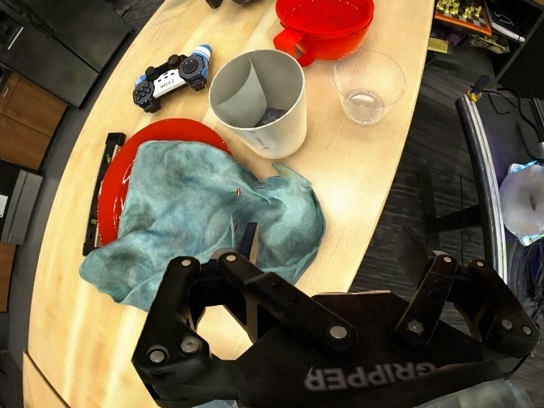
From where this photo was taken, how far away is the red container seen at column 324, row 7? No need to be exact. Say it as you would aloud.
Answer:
Thirty-three centimetres
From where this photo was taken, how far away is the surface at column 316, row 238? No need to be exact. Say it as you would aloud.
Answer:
Thirty-one centimetres
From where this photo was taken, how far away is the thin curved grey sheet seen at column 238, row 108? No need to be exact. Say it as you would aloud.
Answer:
Twenty-six centimetres
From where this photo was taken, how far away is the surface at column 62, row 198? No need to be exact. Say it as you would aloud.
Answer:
Forty-four centimetres
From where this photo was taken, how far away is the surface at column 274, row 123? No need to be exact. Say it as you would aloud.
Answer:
Twenty-three centimetres
